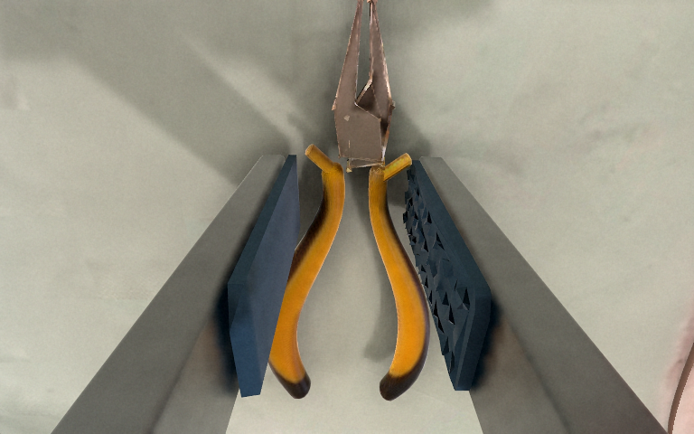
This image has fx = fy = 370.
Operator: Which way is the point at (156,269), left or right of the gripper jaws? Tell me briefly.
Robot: Left for the point at (156,269).
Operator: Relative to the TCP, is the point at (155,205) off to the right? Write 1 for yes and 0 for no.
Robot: 0
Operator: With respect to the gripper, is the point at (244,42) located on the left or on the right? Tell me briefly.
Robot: My answer: left.
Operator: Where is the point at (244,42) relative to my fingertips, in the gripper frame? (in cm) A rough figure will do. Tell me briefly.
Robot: Go 2 centimeters left, 4 centimeters up and 1 centimeter forward.
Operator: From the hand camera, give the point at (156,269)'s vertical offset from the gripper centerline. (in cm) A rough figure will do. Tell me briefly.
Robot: The point at (156,269) is 3 centimeters down.
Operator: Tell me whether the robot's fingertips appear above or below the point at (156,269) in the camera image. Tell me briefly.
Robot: In the camera image, the robot's fingertips are above the point at (156,269).
